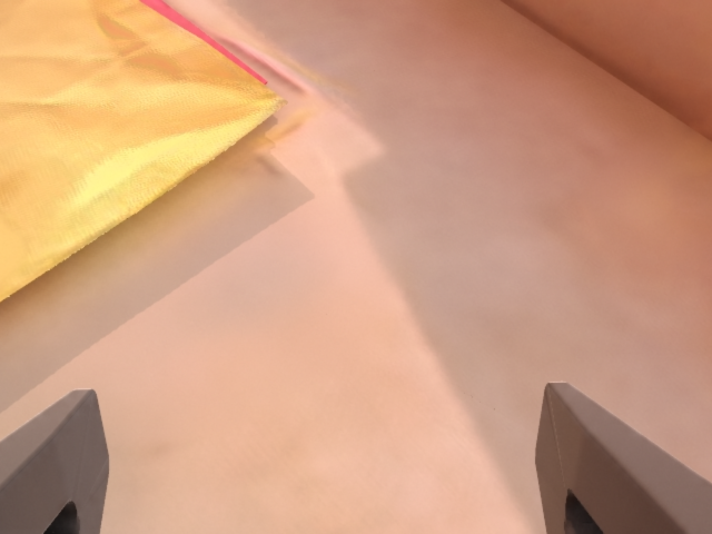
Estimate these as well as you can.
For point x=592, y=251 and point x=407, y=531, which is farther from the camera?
point x=592, y=251
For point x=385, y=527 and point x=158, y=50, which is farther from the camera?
point x=158, y=50
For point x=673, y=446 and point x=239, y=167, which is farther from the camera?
point x=239, y=167
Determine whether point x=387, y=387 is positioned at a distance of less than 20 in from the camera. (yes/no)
yes
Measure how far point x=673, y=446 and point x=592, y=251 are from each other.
3.6 in
